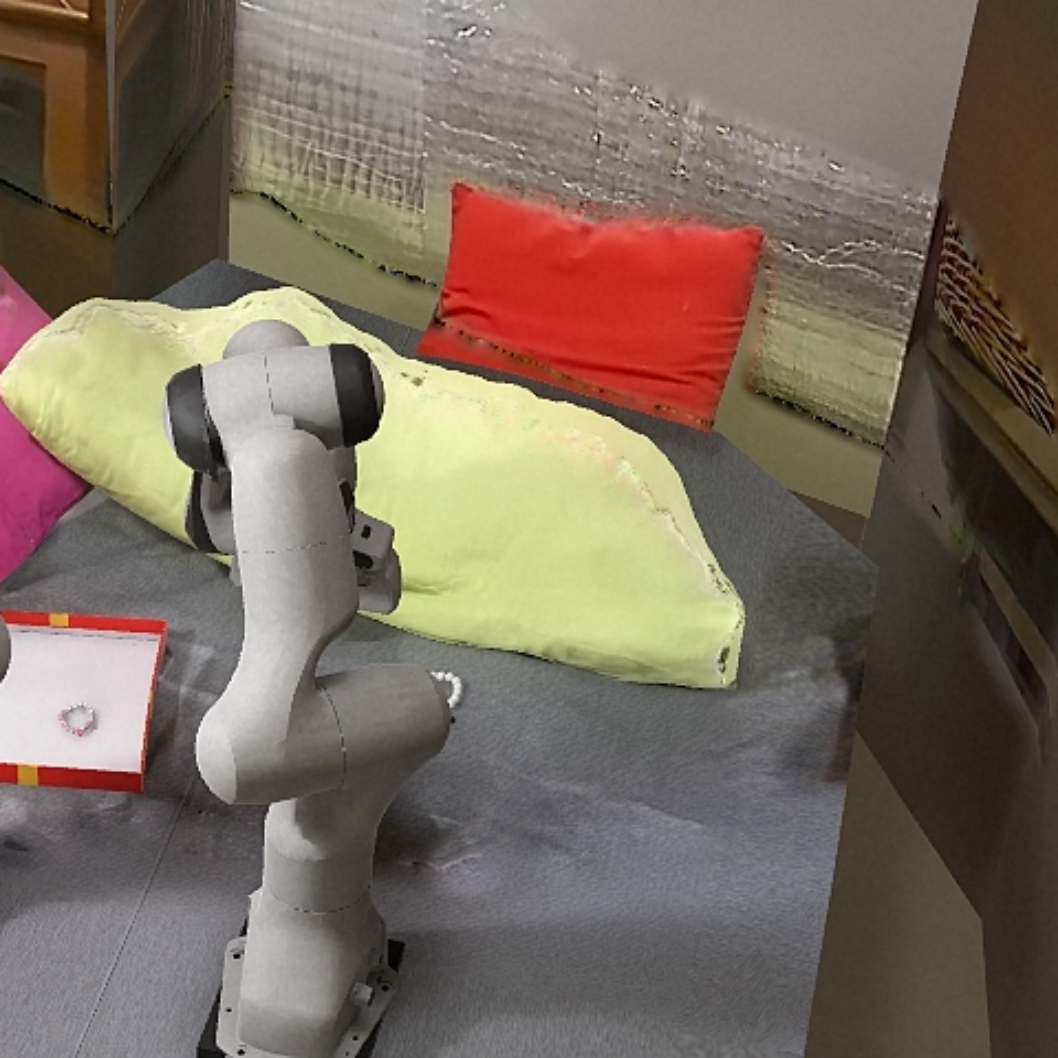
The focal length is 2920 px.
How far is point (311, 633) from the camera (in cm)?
277.7
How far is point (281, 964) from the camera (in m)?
2.94
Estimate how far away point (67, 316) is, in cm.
365.6
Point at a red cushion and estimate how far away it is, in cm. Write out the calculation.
Pixel: (602, 307)
Edges: (449, 254), (742, 331)
Size in pixels = sqrt((742 - 449)**2 + (331 - 254)**2) = 303 px
Real size ~ 41.2 cm
Depth = focal length * real size / size in pixels = 2920 * 41.2 / 303 = 397.0 cm
